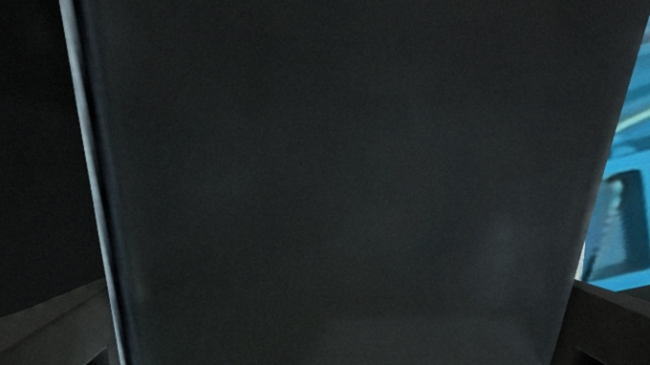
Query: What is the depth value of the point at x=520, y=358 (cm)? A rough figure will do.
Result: 15 cm
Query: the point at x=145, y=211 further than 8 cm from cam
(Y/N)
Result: Y
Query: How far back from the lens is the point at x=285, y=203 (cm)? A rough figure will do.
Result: 12 cm
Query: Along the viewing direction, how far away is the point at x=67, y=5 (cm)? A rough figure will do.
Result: 10 cm
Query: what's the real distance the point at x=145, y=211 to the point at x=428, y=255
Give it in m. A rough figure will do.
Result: 0.04 m
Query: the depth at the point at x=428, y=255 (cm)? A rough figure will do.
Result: 13 cm
